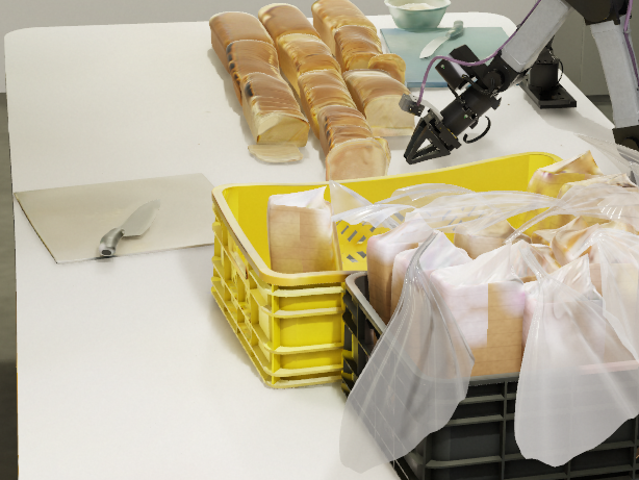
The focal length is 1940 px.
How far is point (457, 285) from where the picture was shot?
2.52 m

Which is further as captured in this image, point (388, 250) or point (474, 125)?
point (474, 125)

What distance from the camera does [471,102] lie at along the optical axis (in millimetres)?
3635

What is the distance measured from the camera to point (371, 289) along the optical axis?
2783 mm

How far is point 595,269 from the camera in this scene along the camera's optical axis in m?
2.65

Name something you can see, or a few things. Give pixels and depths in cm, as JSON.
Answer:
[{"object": "bagged loaf", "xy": [479, 303], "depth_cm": 253.2}]

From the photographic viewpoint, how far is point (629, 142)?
347.7cm

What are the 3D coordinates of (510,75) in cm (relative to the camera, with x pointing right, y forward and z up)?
(35.2, 357.6, 30.3)

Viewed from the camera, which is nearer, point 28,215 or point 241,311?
point 241,311

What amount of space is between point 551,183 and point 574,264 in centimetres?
45.0

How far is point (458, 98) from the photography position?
11.954 feet

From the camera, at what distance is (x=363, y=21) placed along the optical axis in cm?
450.7

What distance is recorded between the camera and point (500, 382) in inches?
98.06

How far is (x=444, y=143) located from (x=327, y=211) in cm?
86.3

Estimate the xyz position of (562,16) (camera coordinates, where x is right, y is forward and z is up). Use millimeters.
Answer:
(438, 3497, 403)

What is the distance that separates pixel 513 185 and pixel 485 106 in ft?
1.30

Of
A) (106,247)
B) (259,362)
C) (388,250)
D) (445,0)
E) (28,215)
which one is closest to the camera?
(388,250)

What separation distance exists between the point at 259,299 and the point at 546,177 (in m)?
0.51
